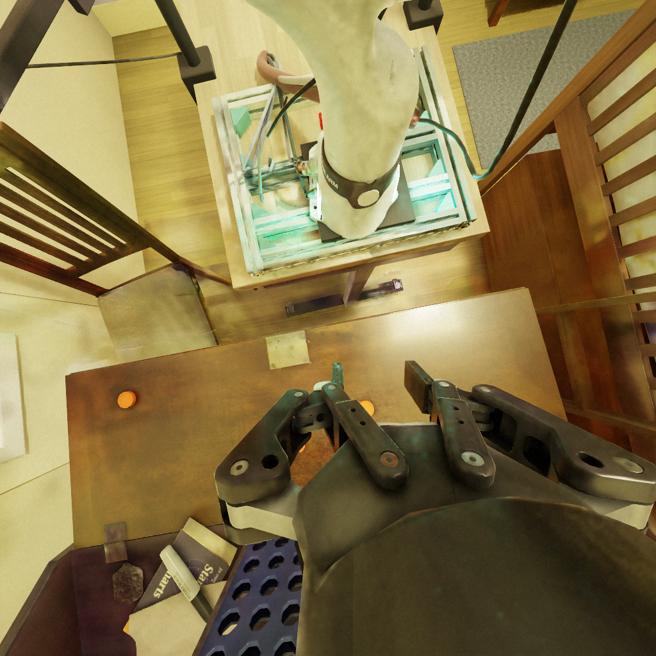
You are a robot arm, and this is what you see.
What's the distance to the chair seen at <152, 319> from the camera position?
77.0 cm
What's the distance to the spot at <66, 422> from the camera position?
78.1 cm
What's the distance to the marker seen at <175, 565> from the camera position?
35.3 cm
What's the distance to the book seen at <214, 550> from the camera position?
37.1 cm
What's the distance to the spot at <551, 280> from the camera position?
88.3 cm
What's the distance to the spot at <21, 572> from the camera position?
62.2 cm
